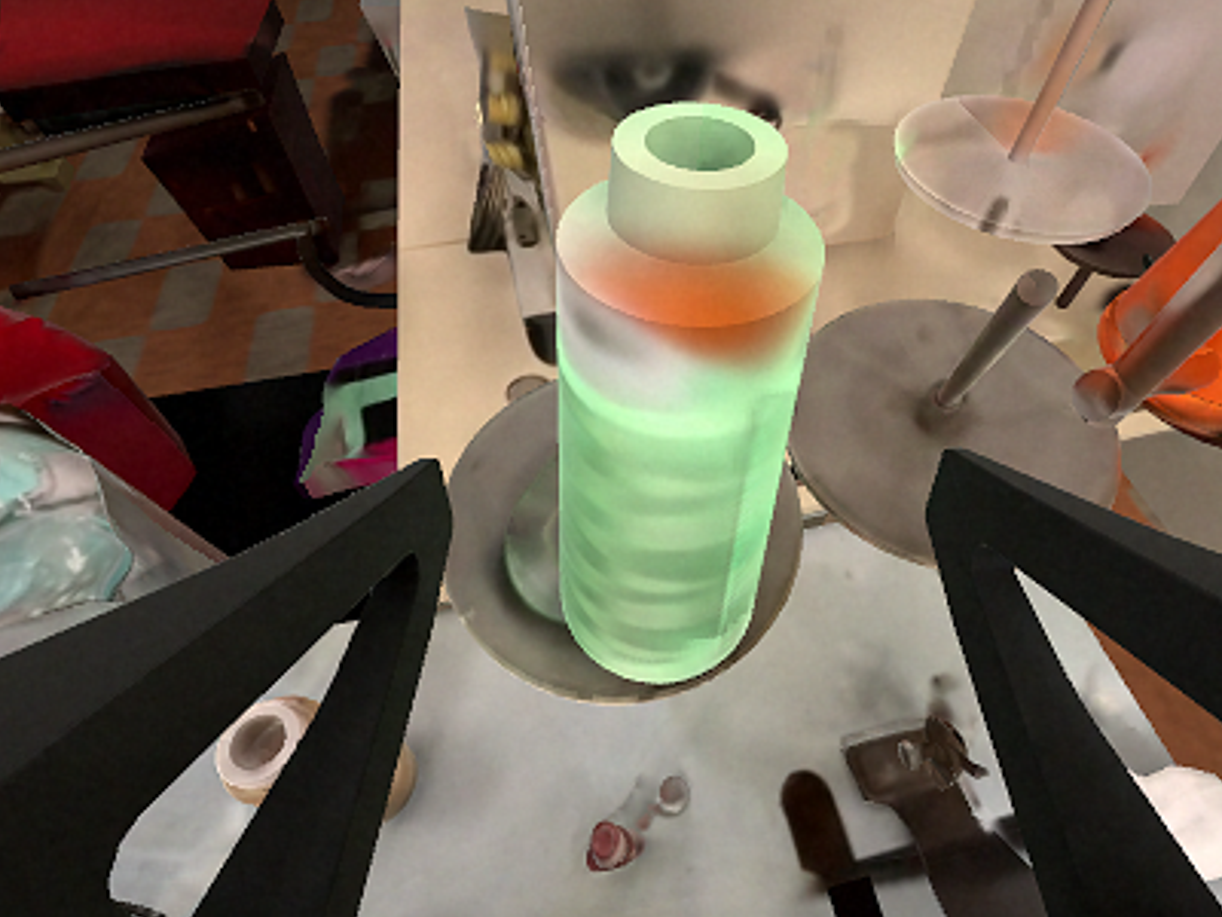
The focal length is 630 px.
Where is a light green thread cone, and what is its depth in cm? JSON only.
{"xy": [640, 554], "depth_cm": 11.8}
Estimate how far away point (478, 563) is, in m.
0.183
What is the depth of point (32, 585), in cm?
43.6
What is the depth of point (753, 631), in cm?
17.5
